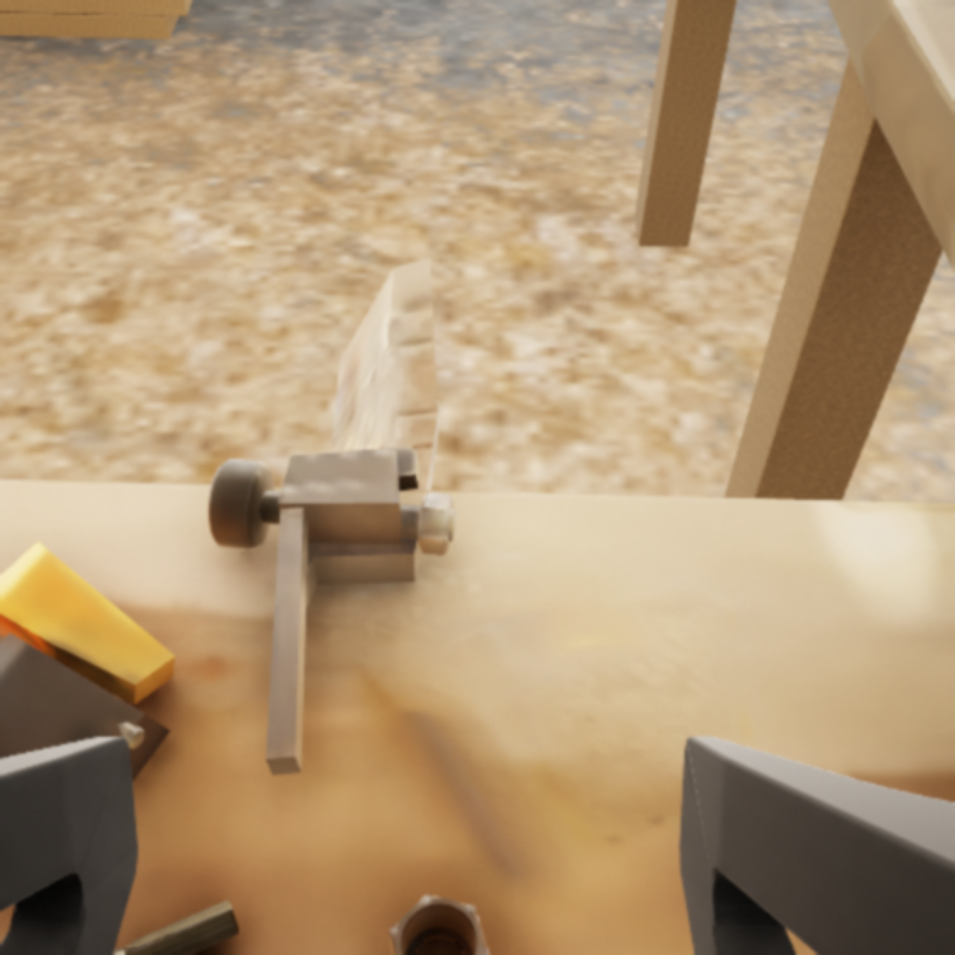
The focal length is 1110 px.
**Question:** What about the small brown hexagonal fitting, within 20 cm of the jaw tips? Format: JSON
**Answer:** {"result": true}

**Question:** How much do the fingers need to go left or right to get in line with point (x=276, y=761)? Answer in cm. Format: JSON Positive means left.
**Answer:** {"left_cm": 3.2}

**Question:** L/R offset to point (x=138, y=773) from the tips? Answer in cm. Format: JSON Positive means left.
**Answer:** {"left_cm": 6.5}

